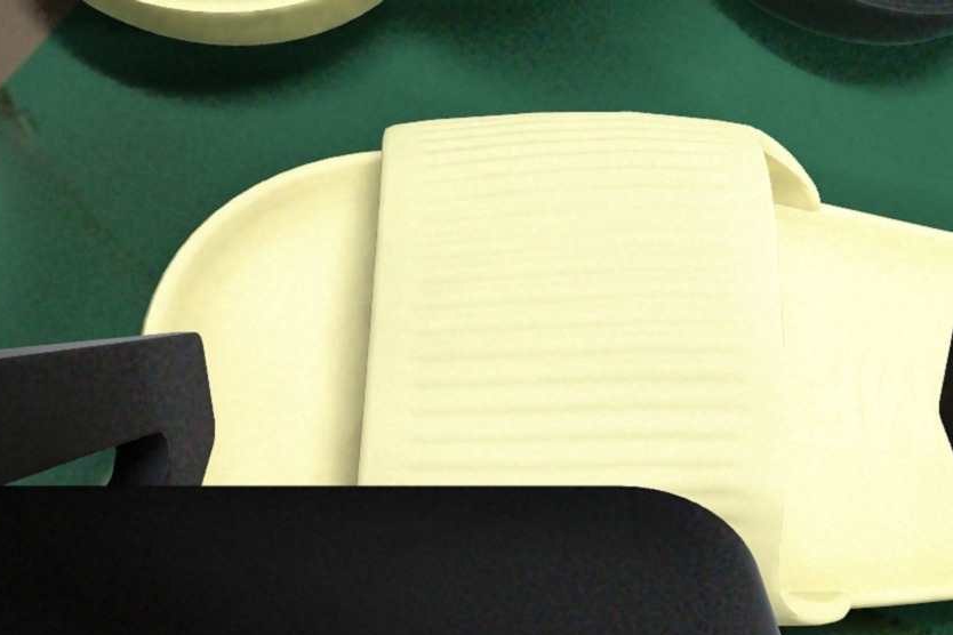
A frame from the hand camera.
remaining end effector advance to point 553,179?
The axial distance from the jaws to point 553,179 is 0.069 m.

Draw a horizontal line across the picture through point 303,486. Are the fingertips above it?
Yes.

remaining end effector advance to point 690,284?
The axial distance from the jaws to point 690,284 is 0.049 m.

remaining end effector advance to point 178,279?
The axial distance from the jaws to point 178,279 is 0.072 m.

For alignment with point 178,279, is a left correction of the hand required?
Yes

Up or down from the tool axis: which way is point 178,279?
To aim directly at point 178,279, the end effector must shift, in its own frame, down.

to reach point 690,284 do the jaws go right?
Yes

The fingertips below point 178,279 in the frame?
Yes.

